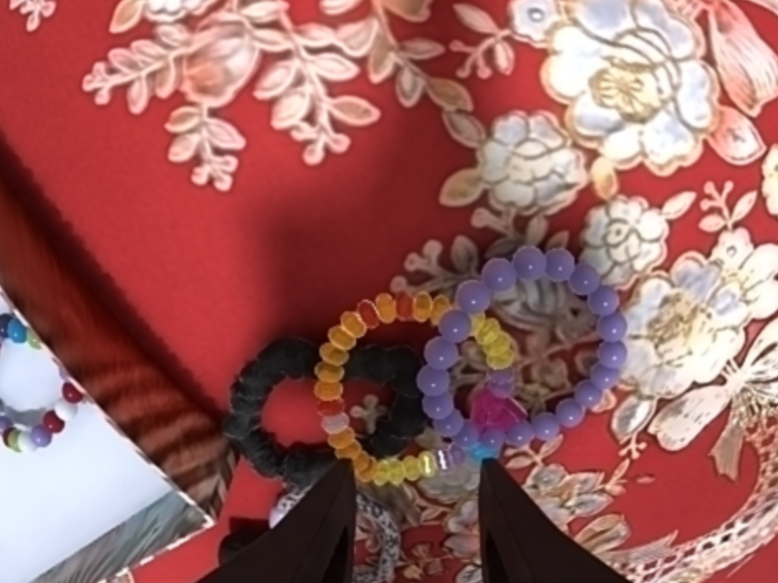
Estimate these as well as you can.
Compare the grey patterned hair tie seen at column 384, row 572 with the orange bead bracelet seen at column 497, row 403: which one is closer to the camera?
orange bead bracelet
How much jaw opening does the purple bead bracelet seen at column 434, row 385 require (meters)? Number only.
0.068
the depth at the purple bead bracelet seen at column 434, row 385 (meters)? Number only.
0.143
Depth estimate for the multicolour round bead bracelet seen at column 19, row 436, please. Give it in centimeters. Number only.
15.2
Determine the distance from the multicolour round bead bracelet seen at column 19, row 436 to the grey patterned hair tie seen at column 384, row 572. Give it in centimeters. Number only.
16.6
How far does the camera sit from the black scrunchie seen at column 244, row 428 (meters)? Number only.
0.159
